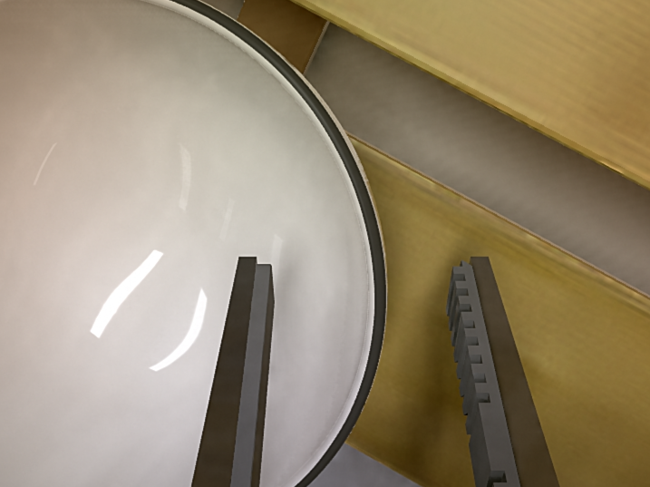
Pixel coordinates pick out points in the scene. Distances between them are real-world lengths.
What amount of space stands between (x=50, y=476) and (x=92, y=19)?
0.102m

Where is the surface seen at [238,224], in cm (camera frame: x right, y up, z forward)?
(-2.3, 0.5, 18.5)

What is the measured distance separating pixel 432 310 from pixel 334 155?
8.1 cm

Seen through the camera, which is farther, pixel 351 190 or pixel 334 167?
pixel 334 167

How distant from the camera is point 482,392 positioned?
0.114 metres

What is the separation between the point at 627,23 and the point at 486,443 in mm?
78

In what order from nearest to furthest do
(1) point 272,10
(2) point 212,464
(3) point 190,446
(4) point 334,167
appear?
(2) point 212,464, (4) point 334,167, (3) point 190,446, (1) point 272,10

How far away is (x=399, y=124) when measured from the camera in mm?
259

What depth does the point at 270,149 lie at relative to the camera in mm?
170

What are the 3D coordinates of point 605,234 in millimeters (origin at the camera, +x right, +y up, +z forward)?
(102, 3, 254)

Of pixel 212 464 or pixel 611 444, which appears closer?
pixel 212 464

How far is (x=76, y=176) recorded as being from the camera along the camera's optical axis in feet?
0.600

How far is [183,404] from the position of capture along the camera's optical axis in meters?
0.182

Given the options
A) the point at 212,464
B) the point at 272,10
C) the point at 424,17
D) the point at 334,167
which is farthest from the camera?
the point at 272,10

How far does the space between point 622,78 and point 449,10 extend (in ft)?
0.110

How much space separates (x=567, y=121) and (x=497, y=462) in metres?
0.064

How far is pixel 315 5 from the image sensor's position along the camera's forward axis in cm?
13.4

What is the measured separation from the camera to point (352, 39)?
25.6 cm

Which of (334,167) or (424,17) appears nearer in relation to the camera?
(424,17)

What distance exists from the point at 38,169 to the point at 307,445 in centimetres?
9.8

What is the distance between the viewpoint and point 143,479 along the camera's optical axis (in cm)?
16.5

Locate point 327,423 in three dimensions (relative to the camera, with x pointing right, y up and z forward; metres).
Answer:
(0.001, -0.036, 0.141)

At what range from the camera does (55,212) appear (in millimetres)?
185
